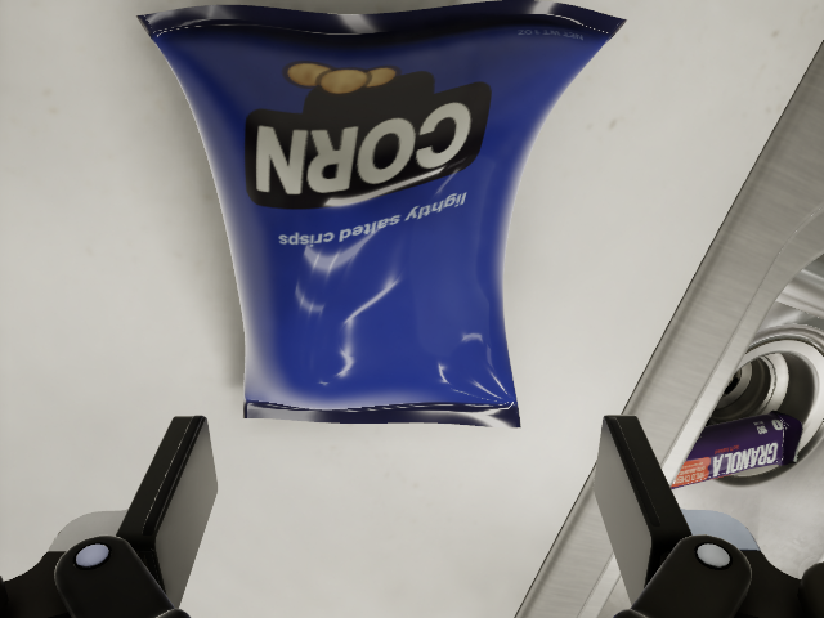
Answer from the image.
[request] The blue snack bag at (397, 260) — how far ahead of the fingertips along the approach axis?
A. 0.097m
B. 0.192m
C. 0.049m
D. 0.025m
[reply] C
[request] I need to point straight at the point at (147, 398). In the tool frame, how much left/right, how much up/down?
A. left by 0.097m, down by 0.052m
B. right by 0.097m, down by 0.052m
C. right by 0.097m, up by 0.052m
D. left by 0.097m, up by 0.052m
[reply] A
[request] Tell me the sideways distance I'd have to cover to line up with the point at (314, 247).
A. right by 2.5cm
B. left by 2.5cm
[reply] B
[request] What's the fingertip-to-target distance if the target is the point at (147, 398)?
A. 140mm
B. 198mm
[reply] A
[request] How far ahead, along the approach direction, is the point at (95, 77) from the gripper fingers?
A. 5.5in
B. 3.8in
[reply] B
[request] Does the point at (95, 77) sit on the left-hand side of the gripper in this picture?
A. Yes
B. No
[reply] A
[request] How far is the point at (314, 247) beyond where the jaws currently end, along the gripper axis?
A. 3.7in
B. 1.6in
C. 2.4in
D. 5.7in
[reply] B
